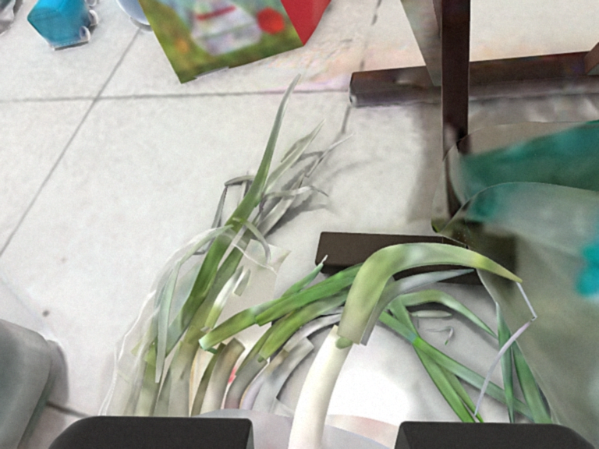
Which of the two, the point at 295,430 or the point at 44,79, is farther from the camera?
the point at 44,79

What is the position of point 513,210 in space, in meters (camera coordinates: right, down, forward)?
(0.117, -0.008, 0.238)

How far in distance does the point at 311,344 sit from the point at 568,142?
0.240 meters

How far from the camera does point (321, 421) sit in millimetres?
149

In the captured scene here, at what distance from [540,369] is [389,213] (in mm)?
199

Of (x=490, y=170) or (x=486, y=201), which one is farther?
(x=490, y=170)

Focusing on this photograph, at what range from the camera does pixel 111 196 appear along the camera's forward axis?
545mm

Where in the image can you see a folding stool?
(438, 34)

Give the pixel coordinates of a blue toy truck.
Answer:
[77,19]

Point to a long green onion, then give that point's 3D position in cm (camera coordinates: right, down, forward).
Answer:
(361,305), at (2.1, 2.8, 15.1)

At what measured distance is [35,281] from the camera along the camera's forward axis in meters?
0.509

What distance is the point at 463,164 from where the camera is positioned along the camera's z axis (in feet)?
1.014

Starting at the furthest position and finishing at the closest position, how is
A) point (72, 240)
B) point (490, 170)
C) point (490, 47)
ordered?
point (72, 240), point (490, 47), point (490, 170)

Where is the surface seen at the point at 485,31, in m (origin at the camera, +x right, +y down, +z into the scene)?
(0.213, -0.221, 0.500)

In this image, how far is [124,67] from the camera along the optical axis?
686mm

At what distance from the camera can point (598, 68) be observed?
380 mm

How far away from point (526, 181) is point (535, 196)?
0.285 feet

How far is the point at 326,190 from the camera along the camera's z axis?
17.85 inches

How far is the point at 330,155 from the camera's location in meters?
0.475

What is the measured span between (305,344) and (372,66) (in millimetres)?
342
